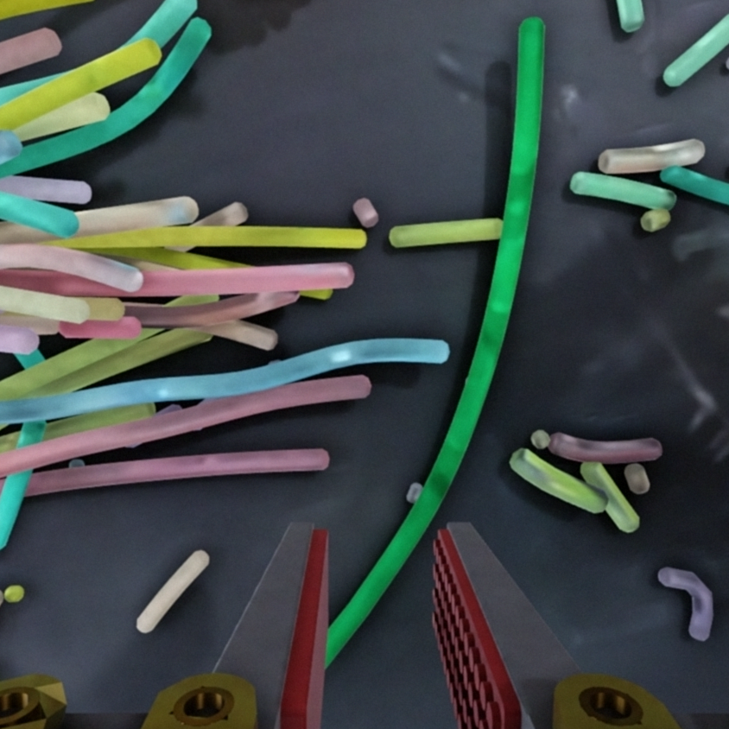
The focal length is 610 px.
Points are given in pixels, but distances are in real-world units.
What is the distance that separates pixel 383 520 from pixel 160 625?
82mm

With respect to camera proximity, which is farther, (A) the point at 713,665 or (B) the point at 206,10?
(A) the point at 713,665

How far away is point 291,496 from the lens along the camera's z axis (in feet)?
0.65

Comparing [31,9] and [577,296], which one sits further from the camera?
[577,296]

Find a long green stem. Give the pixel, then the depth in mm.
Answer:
[478, 388], 186 mm

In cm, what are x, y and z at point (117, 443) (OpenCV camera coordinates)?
(-7.2, 2.3, 17.8)

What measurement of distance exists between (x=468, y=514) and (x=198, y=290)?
112 mm

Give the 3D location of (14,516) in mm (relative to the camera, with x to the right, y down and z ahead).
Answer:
(-105, 45, 182)

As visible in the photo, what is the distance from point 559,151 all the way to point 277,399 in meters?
0.11

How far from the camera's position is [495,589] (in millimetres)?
97

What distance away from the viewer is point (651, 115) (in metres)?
0.19

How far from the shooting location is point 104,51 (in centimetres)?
18.5

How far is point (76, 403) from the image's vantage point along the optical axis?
17.6cm

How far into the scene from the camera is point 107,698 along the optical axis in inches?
8.09

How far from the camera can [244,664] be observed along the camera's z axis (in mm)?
76

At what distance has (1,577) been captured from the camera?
0.659 feet

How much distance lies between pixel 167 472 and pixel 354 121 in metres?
0.12

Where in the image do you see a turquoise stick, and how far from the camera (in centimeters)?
(13, 498), 18.1 centimeters

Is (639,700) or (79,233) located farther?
(79,233)
